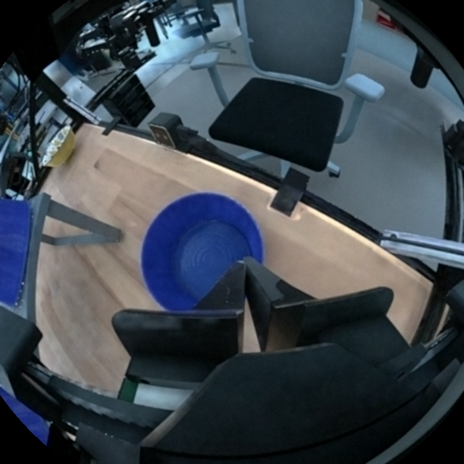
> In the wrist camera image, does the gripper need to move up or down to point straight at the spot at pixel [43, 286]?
Down.
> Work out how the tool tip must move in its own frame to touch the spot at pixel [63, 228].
0.332 m left, 0.037 m down, 0.191 m forward.
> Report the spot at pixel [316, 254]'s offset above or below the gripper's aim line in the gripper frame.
0.032 m down.
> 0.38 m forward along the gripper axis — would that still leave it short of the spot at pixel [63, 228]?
No.
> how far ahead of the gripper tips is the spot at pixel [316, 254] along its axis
Approx. 0.071 m.
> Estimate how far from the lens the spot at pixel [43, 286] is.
Approx. 0.266 m.
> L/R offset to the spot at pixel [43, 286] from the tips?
0.403 m left.
